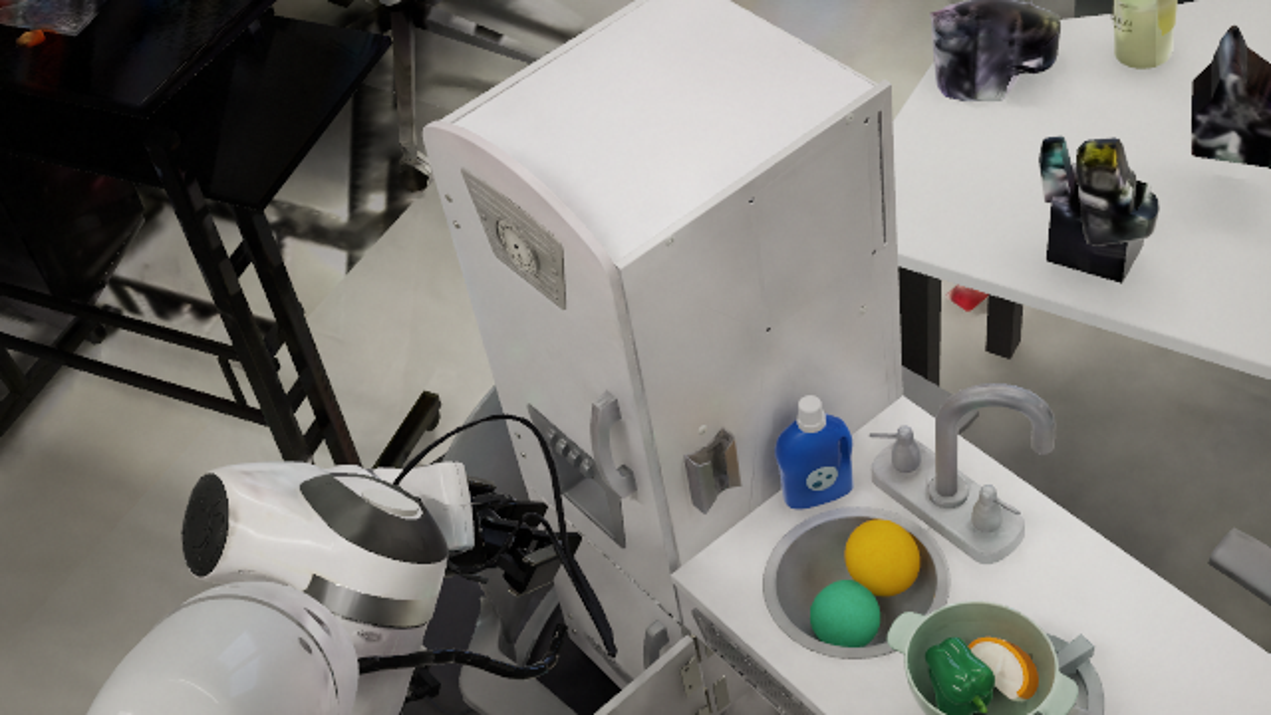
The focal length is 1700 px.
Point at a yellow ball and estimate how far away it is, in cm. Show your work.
Location: (882, 545)
Edge pixels: (851, 534), (915, 580)
Span in the image = √((915 - 851)² + (580 - 534)²) = 79 px
True span ≈ 7.0 cm
Distance from the camera = focal length × true span / span in the image = 1700 × 7.0 / 79 = 150.6 cm
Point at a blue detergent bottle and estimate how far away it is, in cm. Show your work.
Location: (831, 453)
Edge pixels: (778, 468), (851, 454)
Span in the image = √((851 - 778)² + (468 - 454)²) = 74 px
True span ≈ 6.9 cm
Distance from the camera = focal length × true span / span in the image = 1700 × 6.9 / 74 = 158.5 cm
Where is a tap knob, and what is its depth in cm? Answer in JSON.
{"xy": [906, 461], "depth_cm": 155.8}
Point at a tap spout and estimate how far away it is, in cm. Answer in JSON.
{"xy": [944, 469], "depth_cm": 151.2}
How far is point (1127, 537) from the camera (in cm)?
256.8
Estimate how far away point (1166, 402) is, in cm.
273.0
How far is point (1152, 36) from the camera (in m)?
2.278
